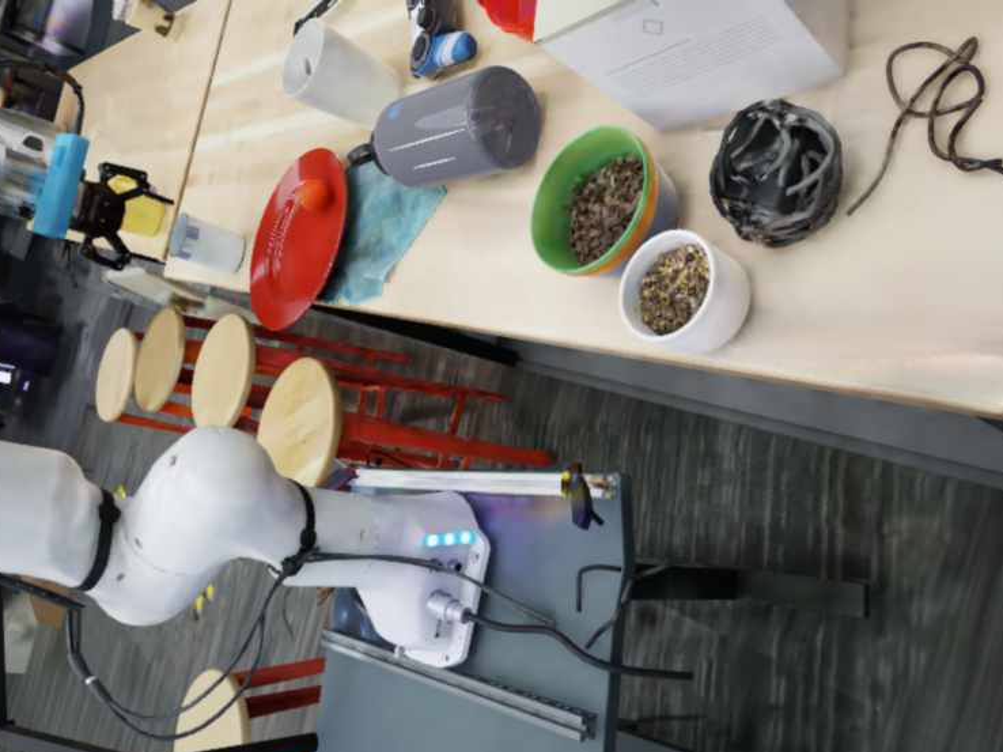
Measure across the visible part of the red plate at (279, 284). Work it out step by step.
Real size ~ 25.6 cm
Edges: (268, 328), (328, 149)
Size in pixels = sqrt((328 - 268)**2 + (328 - 149)**2) = 189 px
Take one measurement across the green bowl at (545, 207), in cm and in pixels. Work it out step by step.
Real size ~ 12.0 cm
Edges: (555, 270), (626, 129)
Size in pixels = sqrt((626 - 555)**2 + (270 - 129)**2) = 158 px
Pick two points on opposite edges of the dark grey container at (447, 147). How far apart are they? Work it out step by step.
Real size ~ 9.2 cm
Edges: (442, 83), (474, 177)
Size in pixels = sqrt((474 - 442)**2 + (177 - 83)**2) = 99 px
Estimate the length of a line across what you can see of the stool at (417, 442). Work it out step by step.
Real size ~ 71.5 cm
Edges: (262, 413), (543, 466)
Size in pixels = sqrt((543 - 262)**2 + (466 - 413)**2) = 286 px
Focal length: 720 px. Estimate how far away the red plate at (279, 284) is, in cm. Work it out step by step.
Depth = focal length * real size / size in pixels = 720 * 25.6 / 189 = 97.5 cm
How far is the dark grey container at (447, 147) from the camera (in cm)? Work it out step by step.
Depth = focal length * real size / size in pixels = 720 * 9.2 / 99 = 66.9 cm
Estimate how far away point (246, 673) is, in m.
1.67
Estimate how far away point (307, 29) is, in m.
0.88
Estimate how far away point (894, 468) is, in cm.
137.1
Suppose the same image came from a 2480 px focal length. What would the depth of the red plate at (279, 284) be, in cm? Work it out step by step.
Depth = focal length * real size / size in pixels = 2480 * 25.6 / 189 = 335.9 cm
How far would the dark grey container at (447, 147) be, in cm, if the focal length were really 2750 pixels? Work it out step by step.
Depth = focal length * real size / size in pixels = 2750 * 9.2 / 99 = 255.6 cm
